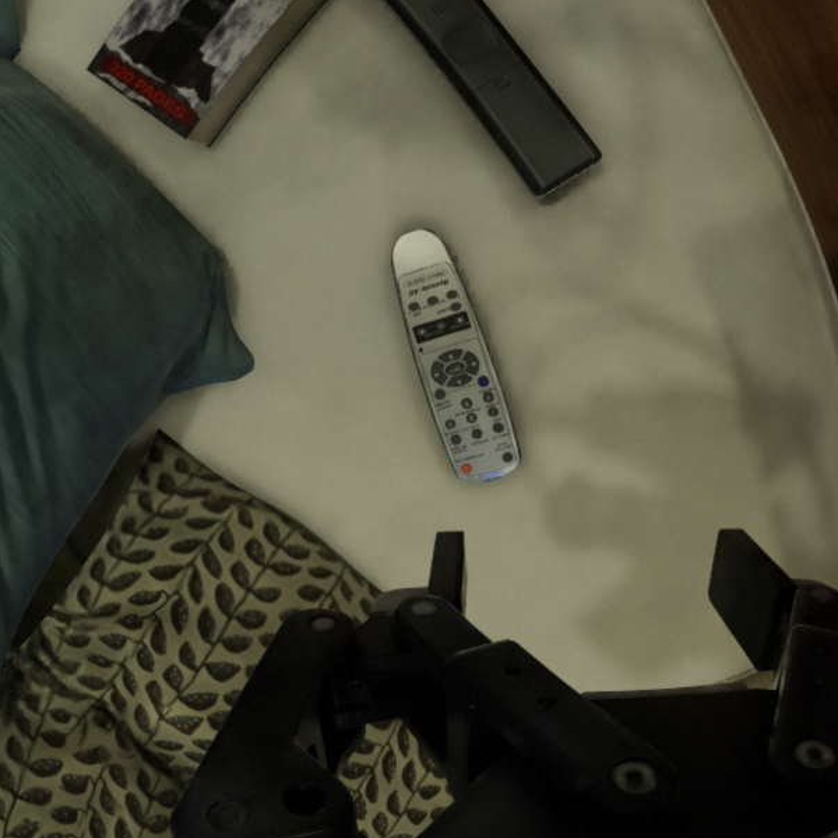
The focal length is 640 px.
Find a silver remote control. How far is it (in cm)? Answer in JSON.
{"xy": [482, 446], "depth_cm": 40.4}
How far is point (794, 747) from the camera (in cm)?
7.2
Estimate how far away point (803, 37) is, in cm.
70.8
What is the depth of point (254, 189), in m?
0.36
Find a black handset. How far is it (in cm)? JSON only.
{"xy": [527, 112], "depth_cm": 32.1}
